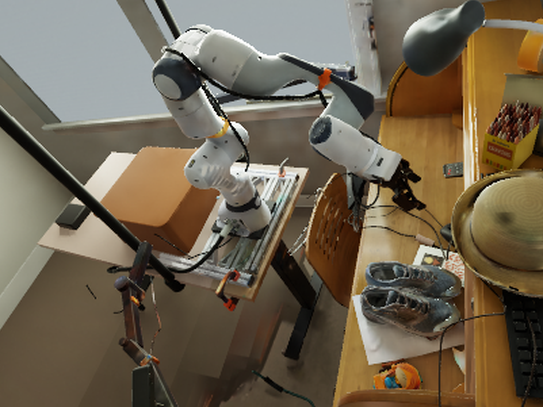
Along the camera's viewing axis, the sneaker located at (416, 310) is 99.9 cm out.
Along the camera's viewing axis, the straw hat located at (532, 234) is 56.0 cm out.
Along the camera's viewing axis, the spot at (297, 276) is 172.7 cm out.
Along the camera's viewing axis, the white paper located at (385, 342) is 105.6 cm out.
Along the camera's viewing axis, the crayon box located at (517, 103) is 74.6 cm out.
